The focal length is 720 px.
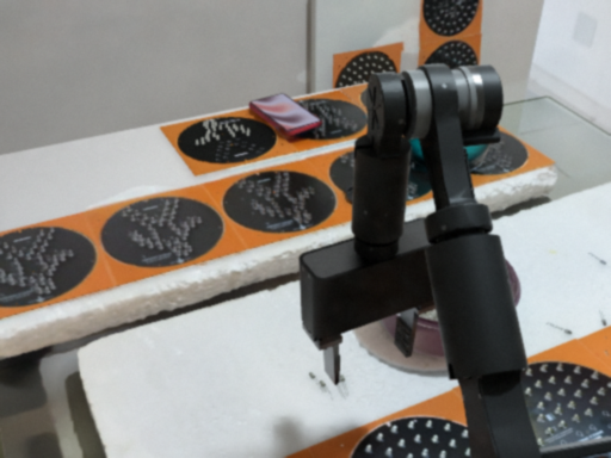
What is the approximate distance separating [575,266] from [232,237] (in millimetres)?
524

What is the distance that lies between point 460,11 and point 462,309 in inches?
61.32

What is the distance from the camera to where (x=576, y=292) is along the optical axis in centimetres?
104.4

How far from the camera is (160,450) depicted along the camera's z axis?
2.660 ft

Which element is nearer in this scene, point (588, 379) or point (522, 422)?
point (522, 422)

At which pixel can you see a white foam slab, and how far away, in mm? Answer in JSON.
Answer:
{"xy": [78, 175], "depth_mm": 1259}

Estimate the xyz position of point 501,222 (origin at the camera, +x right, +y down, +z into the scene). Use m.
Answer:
(0.324, -0.011, 1.191)

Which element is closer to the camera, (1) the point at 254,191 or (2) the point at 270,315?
(2) the point at 270,315

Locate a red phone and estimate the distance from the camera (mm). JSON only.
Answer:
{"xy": [278, 113], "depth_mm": 1415}

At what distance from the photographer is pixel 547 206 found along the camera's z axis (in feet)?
4.035

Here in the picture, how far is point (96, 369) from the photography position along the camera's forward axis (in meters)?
0.911

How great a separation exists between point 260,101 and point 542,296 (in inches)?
27.53

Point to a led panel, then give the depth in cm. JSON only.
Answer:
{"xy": [167, 236], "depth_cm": 110.9}

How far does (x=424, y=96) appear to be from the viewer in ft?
1.873

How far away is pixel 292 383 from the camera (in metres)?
0.895

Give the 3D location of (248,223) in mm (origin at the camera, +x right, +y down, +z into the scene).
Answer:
(-89, -8, 1138)

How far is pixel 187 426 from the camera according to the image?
2.749 ft

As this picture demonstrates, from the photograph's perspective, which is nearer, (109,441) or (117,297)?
(109,441)

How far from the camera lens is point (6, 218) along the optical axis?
45.18 inches

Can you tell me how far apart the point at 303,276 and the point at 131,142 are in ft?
2.630
